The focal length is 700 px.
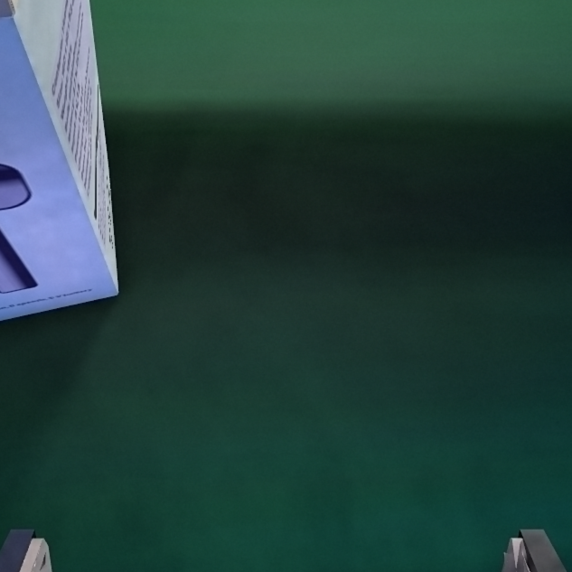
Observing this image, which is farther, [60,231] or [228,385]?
[228,385]

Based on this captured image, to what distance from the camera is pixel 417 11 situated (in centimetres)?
33.9

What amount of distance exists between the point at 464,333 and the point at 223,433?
106 millimetres

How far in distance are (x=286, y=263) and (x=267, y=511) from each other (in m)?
0.097

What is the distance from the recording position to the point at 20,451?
0.813 feet

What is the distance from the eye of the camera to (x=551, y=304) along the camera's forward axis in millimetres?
298

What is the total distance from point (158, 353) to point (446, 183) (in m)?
0.146

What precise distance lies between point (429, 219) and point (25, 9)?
208 millimetres

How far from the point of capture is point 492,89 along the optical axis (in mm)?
330

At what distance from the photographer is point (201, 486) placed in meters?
0.253

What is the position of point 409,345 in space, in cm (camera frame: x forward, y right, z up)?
(28.2, 5.0, -2.4)

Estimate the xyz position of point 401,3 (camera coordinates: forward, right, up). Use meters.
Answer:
(0.339, 0.056, 0.138)

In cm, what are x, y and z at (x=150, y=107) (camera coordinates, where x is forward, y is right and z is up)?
(30.1, -5.9, 7.8)

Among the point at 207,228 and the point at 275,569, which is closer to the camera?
the point at 275,569

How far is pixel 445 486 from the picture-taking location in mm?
266

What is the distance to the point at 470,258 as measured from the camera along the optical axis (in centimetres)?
29.9

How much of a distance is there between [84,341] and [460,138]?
18.7cm

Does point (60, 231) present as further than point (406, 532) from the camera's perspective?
No

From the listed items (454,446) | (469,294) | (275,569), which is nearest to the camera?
(275,569)

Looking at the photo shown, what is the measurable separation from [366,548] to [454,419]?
0.197ft

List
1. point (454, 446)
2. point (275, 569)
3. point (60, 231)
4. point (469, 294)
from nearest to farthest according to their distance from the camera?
point (60, 231) → point (275, 569) → point (454, 446) → point (469, 294)

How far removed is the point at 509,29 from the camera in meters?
0.343

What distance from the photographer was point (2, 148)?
15.9 centimetres
